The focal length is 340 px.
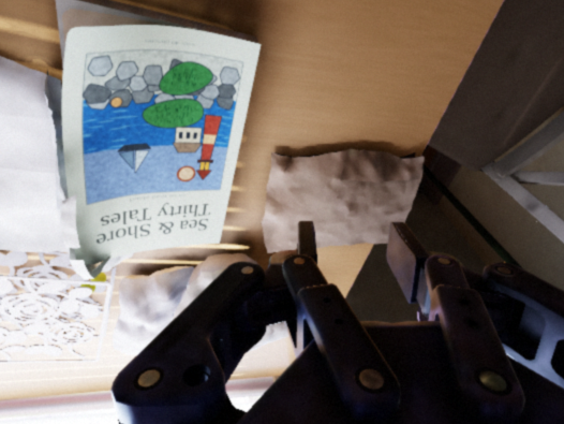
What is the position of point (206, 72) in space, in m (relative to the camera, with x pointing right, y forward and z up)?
(-0.053, 0.239, 0.099)

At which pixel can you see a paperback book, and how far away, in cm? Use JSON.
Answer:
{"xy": [143, 86], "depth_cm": 22.2}

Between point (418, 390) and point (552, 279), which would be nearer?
point (418, 390)

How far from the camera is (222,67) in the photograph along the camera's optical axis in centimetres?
23.9

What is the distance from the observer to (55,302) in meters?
0.35

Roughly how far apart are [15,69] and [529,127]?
31.91 inches

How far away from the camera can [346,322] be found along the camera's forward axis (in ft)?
0.28

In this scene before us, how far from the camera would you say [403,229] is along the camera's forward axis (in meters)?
0.15

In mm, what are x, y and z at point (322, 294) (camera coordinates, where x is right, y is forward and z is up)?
(12, 97, -24)

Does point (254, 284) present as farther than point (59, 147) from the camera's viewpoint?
No

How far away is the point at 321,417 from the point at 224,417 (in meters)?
0.02

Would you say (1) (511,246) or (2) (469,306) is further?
(1) (511,246)

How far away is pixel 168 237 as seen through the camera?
32.2 centimetres

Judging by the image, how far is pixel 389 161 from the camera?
336 mm

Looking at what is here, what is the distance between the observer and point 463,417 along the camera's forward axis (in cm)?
6.9

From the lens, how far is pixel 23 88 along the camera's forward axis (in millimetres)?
243

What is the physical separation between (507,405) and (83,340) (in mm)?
439

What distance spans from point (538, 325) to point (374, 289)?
0.81 metres
